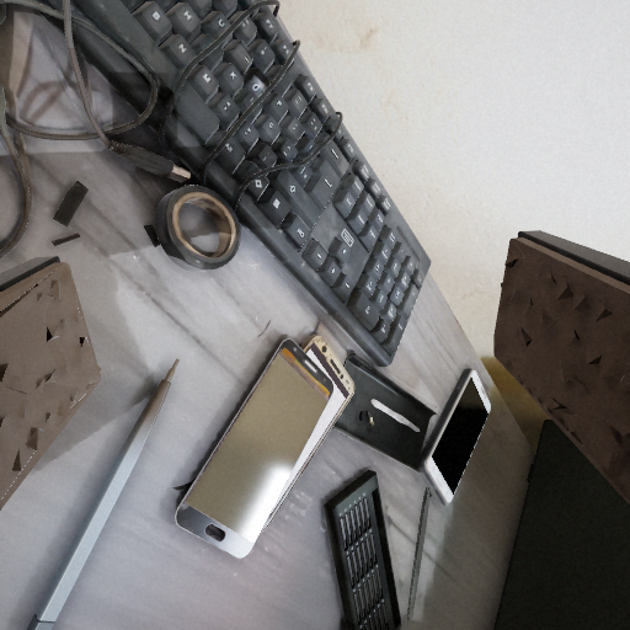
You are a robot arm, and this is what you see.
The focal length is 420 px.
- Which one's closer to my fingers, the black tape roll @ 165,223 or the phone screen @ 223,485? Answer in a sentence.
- It would be the black tape roll.
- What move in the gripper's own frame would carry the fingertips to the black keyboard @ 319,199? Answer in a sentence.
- It's 1.9 centimeters to the right, 1.4 centimeters down and 24.5 centimeters forward in the gripper's frame.
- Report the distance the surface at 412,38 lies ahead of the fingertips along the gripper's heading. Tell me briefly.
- 36.2 centimeters.
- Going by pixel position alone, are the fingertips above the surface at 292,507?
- Yes.
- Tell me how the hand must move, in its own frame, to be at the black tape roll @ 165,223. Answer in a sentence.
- The fingertips will meet the black tape roll @ 165,223 after a gripper-frame move of 7.4 centimeters to the left, 1.6 centimeters down and 17.1 centimeters forward.
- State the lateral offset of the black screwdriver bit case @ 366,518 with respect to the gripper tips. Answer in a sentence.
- It comes to 5.7 centimeters to the right.
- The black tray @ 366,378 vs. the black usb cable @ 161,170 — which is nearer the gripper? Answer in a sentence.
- The black usb cable, it's closer.
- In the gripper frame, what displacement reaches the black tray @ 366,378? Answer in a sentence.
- In the tool frame, the offset from the fingertips to the black tray @ 366,378 is 6.3 centimeters to the right, 17.5 centimeters down and 25.2 centimeters forward.
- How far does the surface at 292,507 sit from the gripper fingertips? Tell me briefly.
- roughly 28.3 centimeters
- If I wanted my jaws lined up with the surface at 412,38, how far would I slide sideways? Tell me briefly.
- Around 10.9 centimeters to the right.
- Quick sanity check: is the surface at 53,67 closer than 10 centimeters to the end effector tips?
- No.
